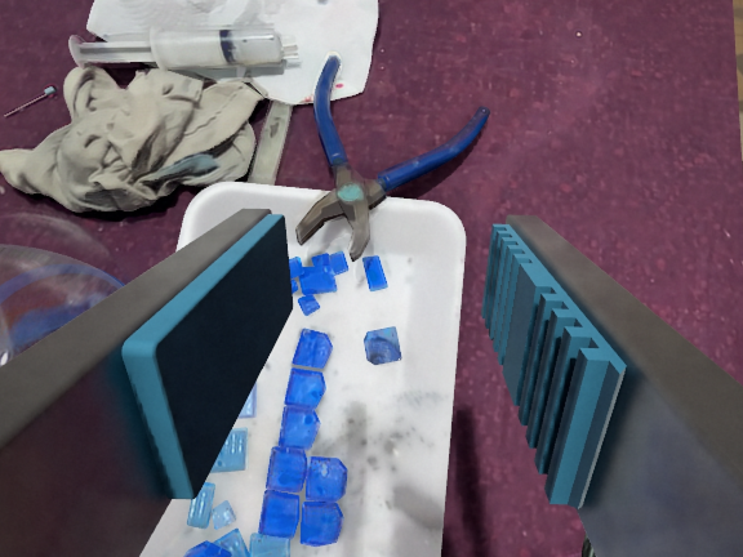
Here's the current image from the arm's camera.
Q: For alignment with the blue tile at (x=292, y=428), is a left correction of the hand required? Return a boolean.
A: True
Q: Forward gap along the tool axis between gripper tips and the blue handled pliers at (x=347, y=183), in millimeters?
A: 144 millimeters
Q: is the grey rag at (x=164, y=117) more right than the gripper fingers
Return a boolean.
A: False
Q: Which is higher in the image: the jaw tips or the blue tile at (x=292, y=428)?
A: The jaw tips
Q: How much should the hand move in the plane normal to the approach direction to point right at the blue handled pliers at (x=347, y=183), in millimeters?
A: Left 27 millimeters, down 12 millimeters
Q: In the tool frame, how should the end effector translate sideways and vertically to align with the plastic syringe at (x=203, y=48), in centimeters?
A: Left 12.1 centimeters, up 5.9 centimeters
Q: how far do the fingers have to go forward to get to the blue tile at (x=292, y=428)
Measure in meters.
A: 0.083 meters
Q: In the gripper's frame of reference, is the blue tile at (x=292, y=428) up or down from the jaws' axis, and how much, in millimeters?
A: Down 129 millimeters
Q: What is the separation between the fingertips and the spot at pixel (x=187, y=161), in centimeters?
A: 21.2 centimeters
